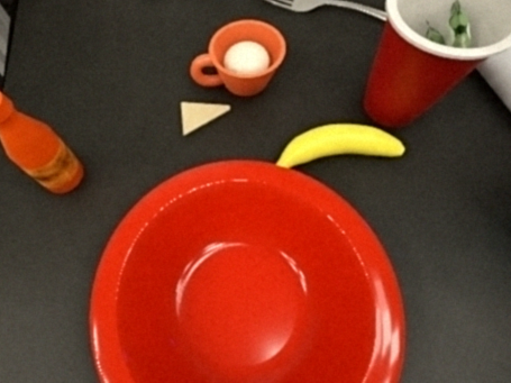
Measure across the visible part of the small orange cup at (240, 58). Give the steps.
True span: about 6.0 cm
Edge pixels: (211, 39), (270, 78)
Span in pixels = sqrt((270 - 211)^2 + (78 - 39)^2) = 71 px
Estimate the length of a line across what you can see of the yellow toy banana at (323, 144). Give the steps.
True span: about 8.3 cm
Edge pixels: (285, 149), (394, 137)
Span in pixels = sqrt((394 - 285)^2 + (149 - 137)^2) = 110 px
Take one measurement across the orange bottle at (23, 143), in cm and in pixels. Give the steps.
True span: about 3.2 cm
Edge pixels: (10, 157), (43, 123)
Span in pixels = sqrt((43 - 10)^2 + (157 - 123)^2) = 47 px
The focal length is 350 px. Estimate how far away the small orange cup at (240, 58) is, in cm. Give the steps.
Distance = focal length * true span / span in pixels = 350 * 6.0 / 71 = 29.6 cm
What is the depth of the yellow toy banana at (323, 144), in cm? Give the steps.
Distance = focal length * true span / span in pixels = 350 * 8.3 / 110 = 26.4 cm
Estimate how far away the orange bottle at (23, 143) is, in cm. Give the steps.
Distance = focal length * true span / span in pixels = 350 * 3.2 / 47 = 23.8 cm
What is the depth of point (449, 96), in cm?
30.2
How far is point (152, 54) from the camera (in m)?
0.349
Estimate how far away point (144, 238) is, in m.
0.223
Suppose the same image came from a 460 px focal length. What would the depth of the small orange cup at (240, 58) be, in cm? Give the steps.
Distance = focal length * true span / span in pixels = 460 * 6.0 / 71 = 38.9 cm
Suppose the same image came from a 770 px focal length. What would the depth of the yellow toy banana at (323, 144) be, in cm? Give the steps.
Distance = focal length * true span / span in pixels = 770 * 8.3 / 110 = 58.1 cm
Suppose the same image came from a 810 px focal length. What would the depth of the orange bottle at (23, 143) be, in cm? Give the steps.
Distance = focal length * true span / span in pixels = 810 * 3.2 / 47 = 55.1 cm
